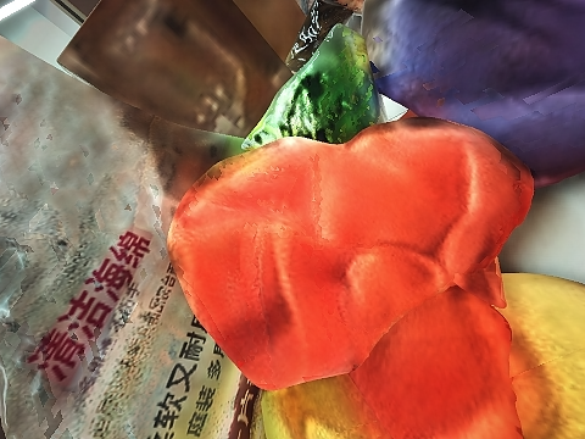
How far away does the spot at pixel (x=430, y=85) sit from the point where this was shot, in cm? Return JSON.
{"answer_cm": 17.5}
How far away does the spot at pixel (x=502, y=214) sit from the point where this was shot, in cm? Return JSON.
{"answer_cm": 13.9}
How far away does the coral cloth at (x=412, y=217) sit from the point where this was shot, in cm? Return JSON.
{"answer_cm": 15.2}
